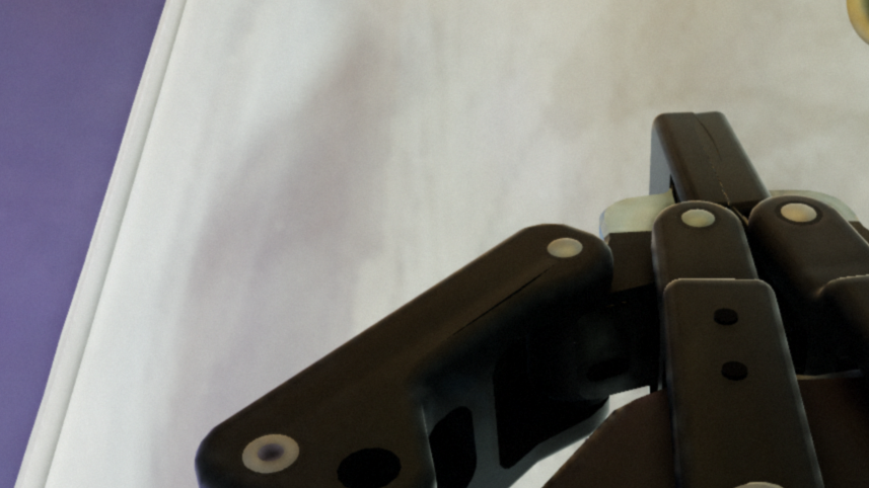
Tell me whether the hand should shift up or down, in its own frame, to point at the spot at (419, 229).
The gripper should go down.

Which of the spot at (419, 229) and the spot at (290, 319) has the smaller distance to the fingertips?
The spot at (419, 229) is nearer.

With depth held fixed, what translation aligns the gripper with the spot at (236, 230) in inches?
Shift 7.0 inches left and 7.6 inches down.

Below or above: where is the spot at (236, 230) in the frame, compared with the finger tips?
In the frame, the spot at (236, 230) is below the finger tips.

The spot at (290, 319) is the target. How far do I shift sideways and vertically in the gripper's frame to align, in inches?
It's 4.9 inches left and 6.9 inches down in the gripper's frame.

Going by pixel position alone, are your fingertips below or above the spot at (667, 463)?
In the 2D image, the fingertips are above the spot at (667, 463).

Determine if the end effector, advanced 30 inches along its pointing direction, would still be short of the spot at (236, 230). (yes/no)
No

